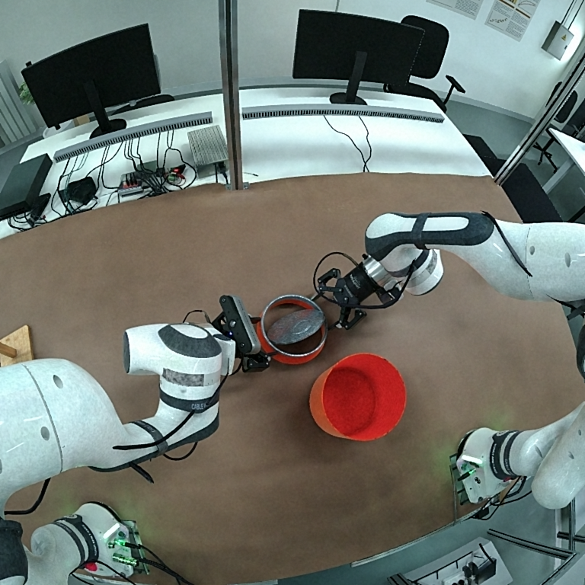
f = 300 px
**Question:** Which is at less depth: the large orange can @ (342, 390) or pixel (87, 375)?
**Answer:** Pixel (87, 375).

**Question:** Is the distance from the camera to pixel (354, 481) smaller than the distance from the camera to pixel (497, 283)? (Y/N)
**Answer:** N.

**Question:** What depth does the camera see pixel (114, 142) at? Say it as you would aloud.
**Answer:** One thousand forty-four millimetres.

